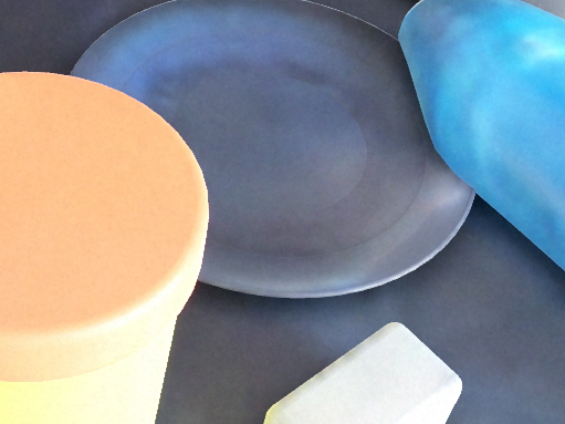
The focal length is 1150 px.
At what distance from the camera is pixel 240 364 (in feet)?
1.110

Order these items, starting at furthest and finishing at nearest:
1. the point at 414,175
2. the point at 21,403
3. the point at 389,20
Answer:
the point at 389,20 > the point at 414,175 > the point at 21,403

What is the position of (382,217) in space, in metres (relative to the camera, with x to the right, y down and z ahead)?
(0.033, 0.002, 0.379)

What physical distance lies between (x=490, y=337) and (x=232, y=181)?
97 millimetres

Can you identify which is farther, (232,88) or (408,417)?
(232,88)

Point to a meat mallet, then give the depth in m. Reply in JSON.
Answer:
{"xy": [338, 419], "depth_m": 0.290}

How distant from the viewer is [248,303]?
354 millimetres

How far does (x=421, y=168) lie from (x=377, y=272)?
2.14 inches

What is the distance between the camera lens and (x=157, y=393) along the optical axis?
271 mm

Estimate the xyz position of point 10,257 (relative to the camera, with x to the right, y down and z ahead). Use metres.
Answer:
(-0.053, 0.009, 0.220)

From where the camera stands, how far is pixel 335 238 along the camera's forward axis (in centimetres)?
37.0

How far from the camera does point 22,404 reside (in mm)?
232

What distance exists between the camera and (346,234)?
37.2cm

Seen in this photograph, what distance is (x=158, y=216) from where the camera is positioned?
0.233 metres

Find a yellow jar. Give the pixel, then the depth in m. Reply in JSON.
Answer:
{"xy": [45, 385], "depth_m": 0.227}

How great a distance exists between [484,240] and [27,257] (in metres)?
0.203

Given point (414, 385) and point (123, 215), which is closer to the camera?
point (123, 215)

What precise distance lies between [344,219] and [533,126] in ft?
0.219

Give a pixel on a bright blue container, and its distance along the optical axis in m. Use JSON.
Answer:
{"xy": [522, 95], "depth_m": 0.373}

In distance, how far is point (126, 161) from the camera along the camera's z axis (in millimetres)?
242
